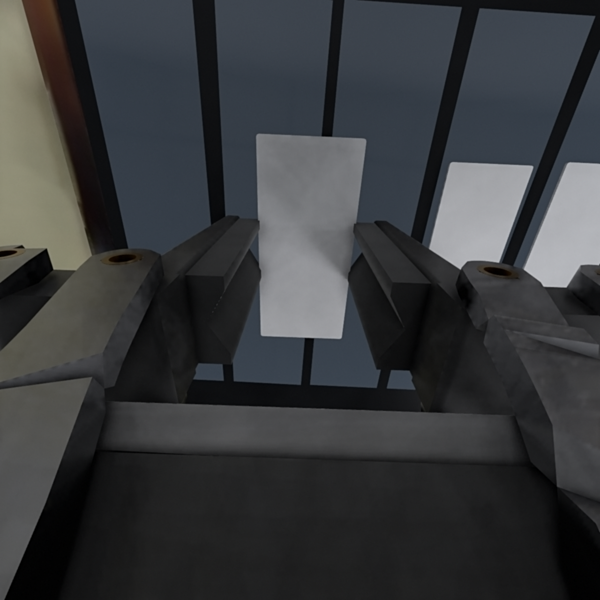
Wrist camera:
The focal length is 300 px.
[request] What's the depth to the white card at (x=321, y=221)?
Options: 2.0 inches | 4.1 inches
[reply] 4.1 inches
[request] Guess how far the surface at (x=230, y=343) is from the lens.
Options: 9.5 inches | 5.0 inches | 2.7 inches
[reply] 2.7 inches
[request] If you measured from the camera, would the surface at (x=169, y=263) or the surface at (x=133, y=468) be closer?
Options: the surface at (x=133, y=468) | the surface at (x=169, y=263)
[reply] the surface at (x=133, y=468)
